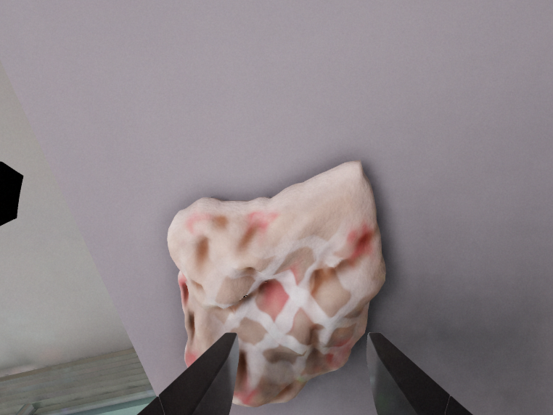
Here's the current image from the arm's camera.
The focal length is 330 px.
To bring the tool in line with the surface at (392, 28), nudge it right.
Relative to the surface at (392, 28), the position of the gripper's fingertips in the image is lower.
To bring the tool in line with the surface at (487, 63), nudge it right.
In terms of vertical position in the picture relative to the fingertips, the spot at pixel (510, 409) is further down.
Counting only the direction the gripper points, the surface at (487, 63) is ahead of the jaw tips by 4 centimetres.
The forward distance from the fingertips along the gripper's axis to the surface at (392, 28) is 4 centimetres.
